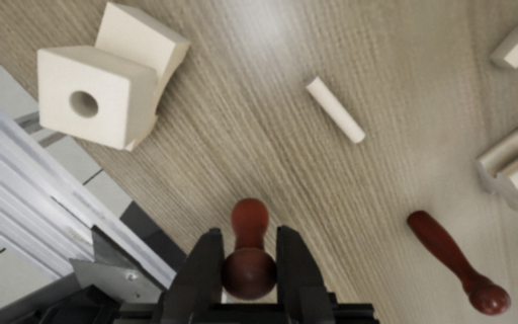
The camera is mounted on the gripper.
[request] Is the wooden block at <127, 26> inside 10 inches of the manipulator's finger tips?
(a) No (b) Yes
[reply] b
[request] What's the sideways correction so the jaws line up with the dark red wooden pin at <423, 229>?
(a) right: 4.7 inches (b) left: 4.7 inches
[reply] a
[request] find the forward offset of the dark red wooden pin at <423, 229> from the fingertips along the gripper's pointing direction
(a) 0.6 inches (b) 1.3 inches (c) 0.8 inches
[reply] b
[request] Sideways and up-down adjustment to point the claw at the wooden round dowel?
(a) left: 2.1 inches and up: 2.2 inches (b) right: 2.1 inches and up: 2.2 inches (c) left: 2.1 inches and down: 2.2 inches (d) right: 2.1 inches and down: 2.2 inches
[reply] b
[request] If the gripper moves 0.82 inches in the direction it points, is it still short of the wooden round dowel, or not?
(a) Yes (b) No
[reply] a
